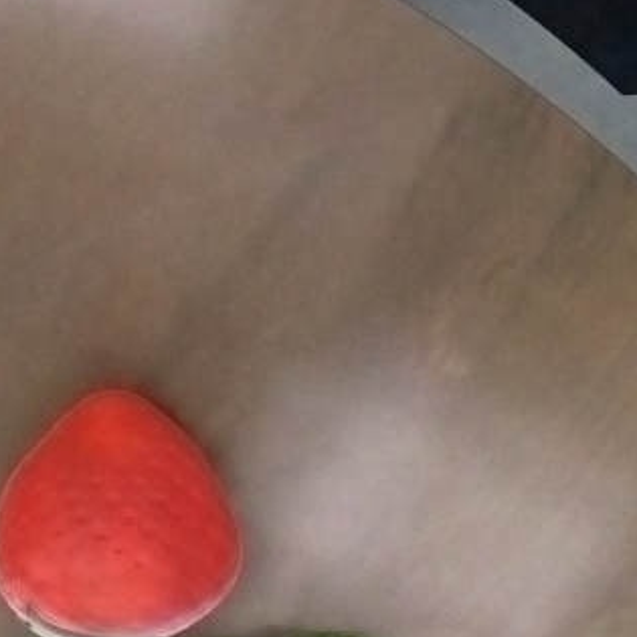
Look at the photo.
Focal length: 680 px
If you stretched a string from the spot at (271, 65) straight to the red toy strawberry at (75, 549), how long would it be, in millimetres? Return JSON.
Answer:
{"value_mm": 88}
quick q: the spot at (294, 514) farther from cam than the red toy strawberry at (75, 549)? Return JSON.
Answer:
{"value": true}
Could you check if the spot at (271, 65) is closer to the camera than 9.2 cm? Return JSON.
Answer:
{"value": false}
